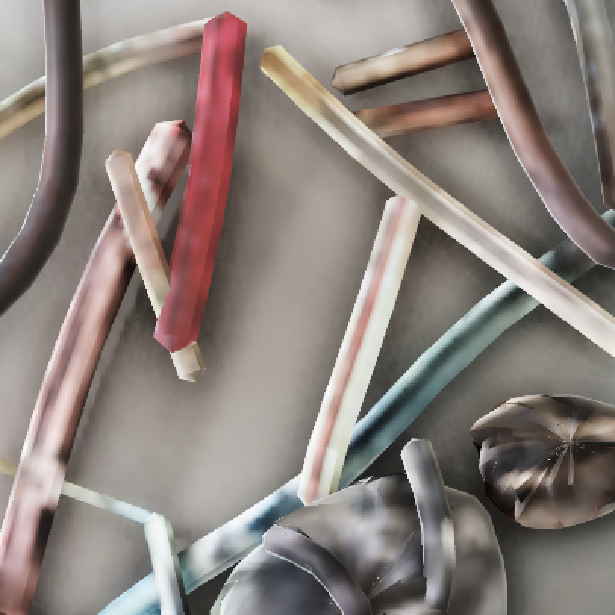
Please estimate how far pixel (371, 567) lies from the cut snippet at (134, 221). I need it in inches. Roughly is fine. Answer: 2
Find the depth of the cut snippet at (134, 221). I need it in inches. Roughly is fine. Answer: 17
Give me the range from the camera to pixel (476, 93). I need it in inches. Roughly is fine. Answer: 17
